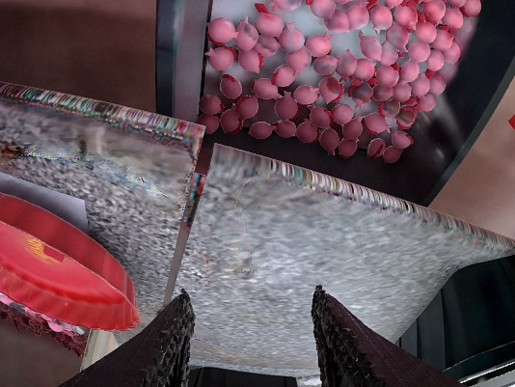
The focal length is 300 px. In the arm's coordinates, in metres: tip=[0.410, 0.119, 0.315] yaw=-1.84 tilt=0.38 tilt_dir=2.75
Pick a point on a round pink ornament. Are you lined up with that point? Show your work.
Round pink ornament: at (320, 44)
Going straight down, the gripper lands at: (260, 43)
Gap right in the picture ≈ 0.074 m
Gap up in the picture ≈ -0.001 m
Picture right, in the arm's axes = (cos(yaw), sin(yaw)) = (cos(-1.84), sin(-1.84)) = (-0.266, -0.964)
Picture up, in the arm's axes = (-sin(yaw), cos(yaw)) = (0.964, -0.266)
Move = gap right × picture right + gap up × picture up = 0.074 × (-0.266, -0.964) + (-0.001) × (0.964, -0.266) = (-0.021, -0.071) m
Goal = tip + move = (0.410, 0.119) + (-0.021, -0.071) = (0.389, 0.048) m
Distance to move = √((-0.021)² + (-0.071)²) = 0.074 m
Lined up (within 0.02 m)? 0.074 ≥ 0.02, so no
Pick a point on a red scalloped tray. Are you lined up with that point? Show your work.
Red scalloped tray: at (19, 269)
Going straight down, the gripper lands at: (260, 43)
Gap right in the picture ≈ -0.314 m
Gap up in the picture ≈ -0.189 m
Picture right, in the arm's axes = (cos(yaw), sin(yaw)) = (cos(-1.84), sin(-1.84)) = (-0.266, -0.964)
Picture up, in the arm's axes = (-sin(yaw), cos(yaw)) = (0.964, -0.266)
Move = gap right × picture right + gap up × picture up = -0.314 × (-0.266, -0.964) + (-0.189) × (0.964, -0.266) = (-0.099, 0.353) m
Goal = tip + move = (0.410, 0.119) + (-0.099, 0.353) = (0.311, 0.472) m
Distance to move = √((-0.099)² + 0.353²) = 0.367 m
Lined up (within 0.02 m)? 0.367 ≥ 0.02, so no
